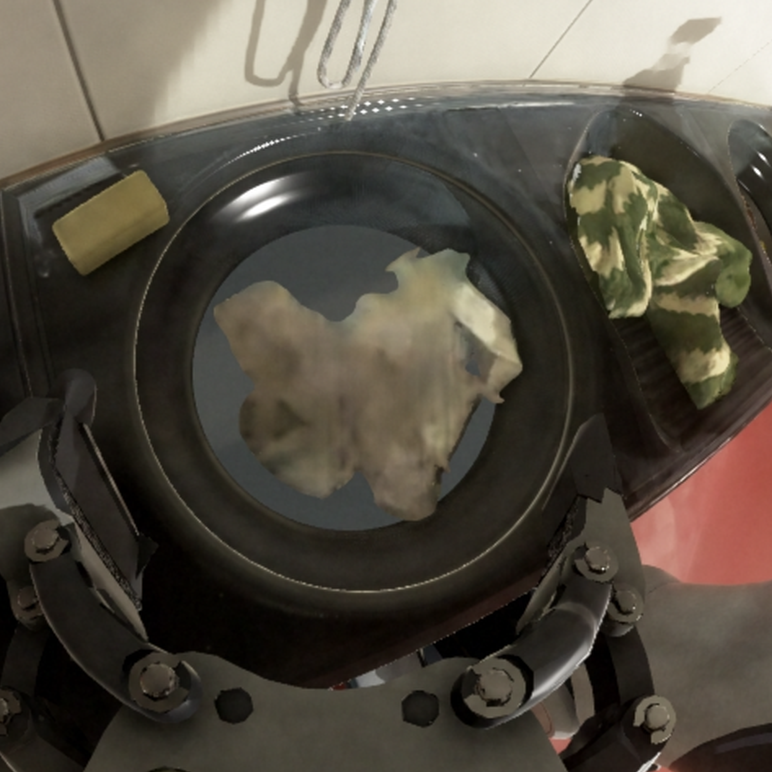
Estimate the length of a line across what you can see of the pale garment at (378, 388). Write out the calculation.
Physical size ~ 24.4 cm
Endpoints: (359, 298), (407, 520)
Size in the image = sqrt((407 - 359)**2 + (520 - 298)**2) = 227 px
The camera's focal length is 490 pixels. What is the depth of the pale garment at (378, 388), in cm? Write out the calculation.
Depth = focal length * physical size / size in the image = 490 * 24.4 / 227 = 52.7 cm
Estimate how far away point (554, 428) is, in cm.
48.4
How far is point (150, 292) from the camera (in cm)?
43.9
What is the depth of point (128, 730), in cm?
5.2
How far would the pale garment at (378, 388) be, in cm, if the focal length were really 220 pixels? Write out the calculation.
Depth = focal length * physical size / size in the image = 220 * 24.4 / 227 = 23.6 cm
